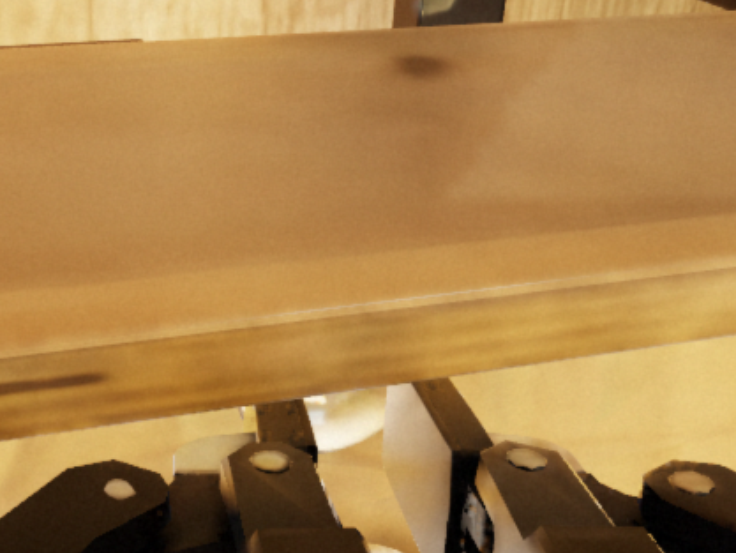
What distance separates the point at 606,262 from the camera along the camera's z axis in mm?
126

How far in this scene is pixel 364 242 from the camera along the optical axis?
0.125 meters

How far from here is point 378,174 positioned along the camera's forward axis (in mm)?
145

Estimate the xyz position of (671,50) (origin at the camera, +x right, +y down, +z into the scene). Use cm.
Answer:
(5.9, -4.5, 21.2)

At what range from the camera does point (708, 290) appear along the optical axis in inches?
5.16

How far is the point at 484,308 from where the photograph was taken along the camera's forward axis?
0.119 metres

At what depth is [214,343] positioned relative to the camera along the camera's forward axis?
0.351 feet

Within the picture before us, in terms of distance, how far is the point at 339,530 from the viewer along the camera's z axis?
0.340 ft

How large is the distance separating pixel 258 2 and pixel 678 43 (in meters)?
0.634

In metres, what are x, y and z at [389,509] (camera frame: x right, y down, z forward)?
(0.004, 0.057, 0.256)

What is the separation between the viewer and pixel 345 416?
0.222 m

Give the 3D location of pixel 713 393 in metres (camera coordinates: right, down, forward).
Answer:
(0.087, 0.029, 0.279)

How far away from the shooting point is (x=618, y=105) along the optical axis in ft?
0.587

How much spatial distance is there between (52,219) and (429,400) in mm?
62
